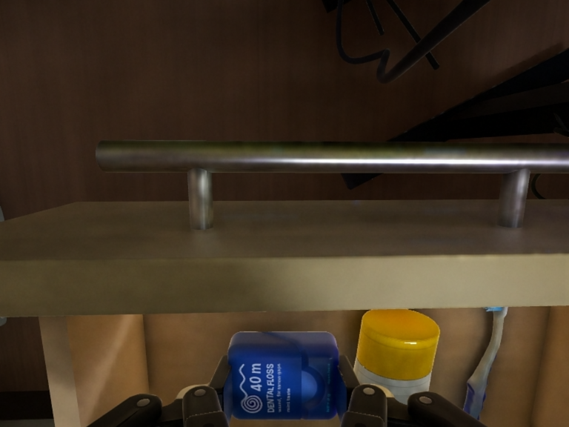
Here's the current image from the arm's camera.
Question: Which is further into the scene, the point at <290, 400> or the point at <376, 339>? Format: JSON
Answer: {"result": "point at <376, 339>"}

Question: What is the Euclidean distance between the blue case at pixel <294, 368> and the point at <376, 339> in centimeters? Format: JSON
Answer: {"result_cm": 5.4}

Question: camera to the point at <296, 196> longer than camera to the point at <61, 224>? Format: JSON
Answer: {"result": true}

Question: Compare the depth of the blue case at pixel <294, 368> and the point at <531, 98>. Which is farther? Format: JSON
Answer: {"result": "point at <531, 98>"}

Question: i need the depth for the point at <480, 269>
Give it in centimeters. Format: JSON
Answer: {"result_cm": 9.7}

